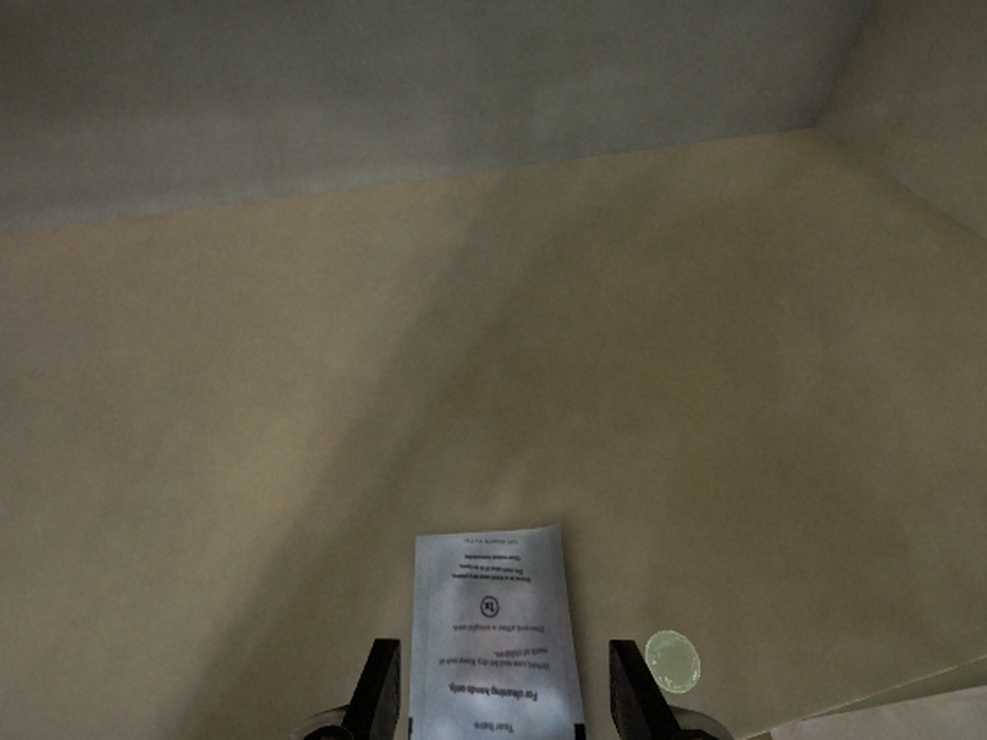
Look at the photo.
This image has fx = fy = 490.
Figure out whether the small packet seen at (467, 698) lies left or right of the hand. left
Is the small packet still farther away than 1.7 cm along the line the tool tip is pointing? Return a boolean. true
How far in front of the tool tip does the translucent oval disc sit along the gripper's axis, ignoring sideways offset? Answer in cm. 3.3
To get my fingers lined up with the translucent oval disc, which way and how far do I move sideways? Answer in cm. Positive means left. -6.0
